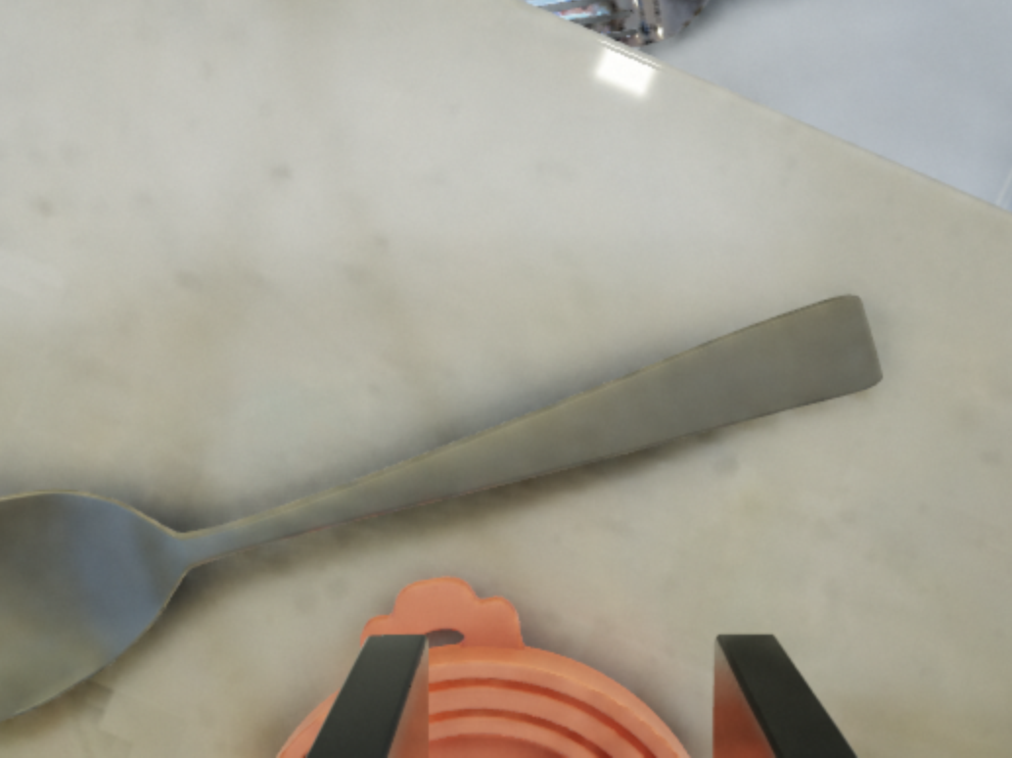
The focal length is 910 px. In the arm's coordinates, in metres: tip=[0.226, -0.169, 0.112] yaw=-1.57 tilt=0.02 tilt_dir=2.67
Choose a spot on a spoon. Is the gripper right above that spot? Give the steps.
Spoon: at (0, 617)
Where the gripper would land: (561, 554)
Offset right in the picture ≈ -0.105 m
Offset up in the picture ≈ -0.012 m
Picture right, in the arm's axes = (cos(yaw), sin(yaw)) = (cos(-1.57), sin(-1.57)) = (0.001, -1.000)
Picture up, in the arm's axes = (-sin(yaw), cos(yaw)) = (1.000, 0.001)
Move = offset right × picture right + offset up × picture up = -0.105 × (0.001, -1.000) + (-0.012) × (1.000, 0.001) = (-0.012, 0.105) m
New position = tip + move = (0.226, -0.169) + (-0.012, 0.105) = (0.214, -0.064) m
Length of the move = √((-0.012)² + 0.105²) = 0.106 m
Lined up (within 0.02 m)? 0.106 ≥ 0.02, so no
